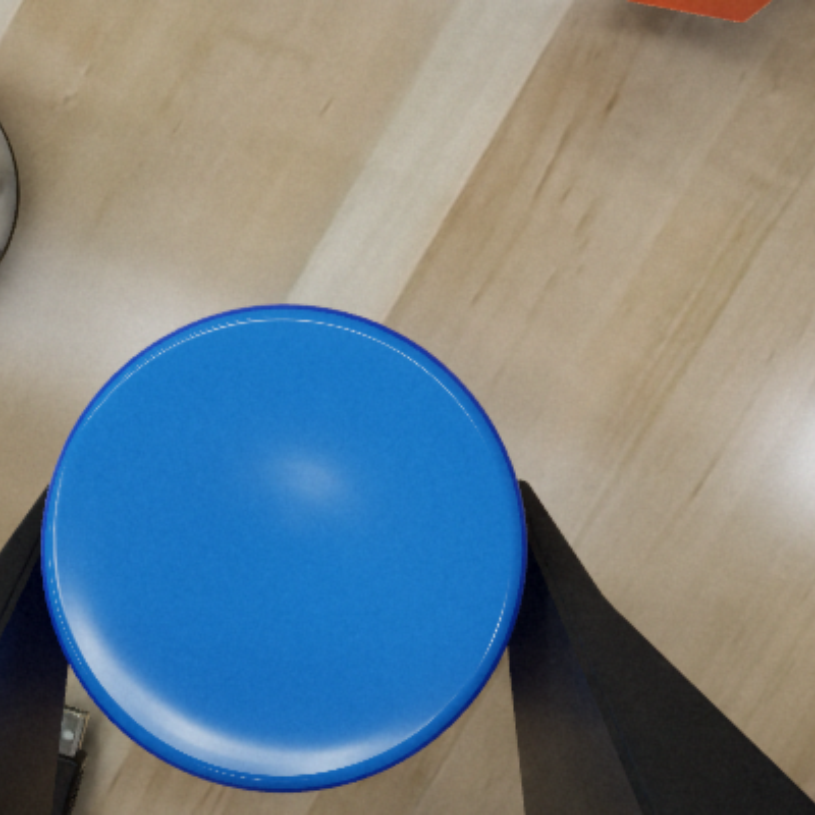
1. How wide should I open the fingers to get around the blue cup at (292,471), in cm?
6.2 cm
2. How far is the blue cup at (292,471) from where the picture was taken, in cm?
12.8 cm
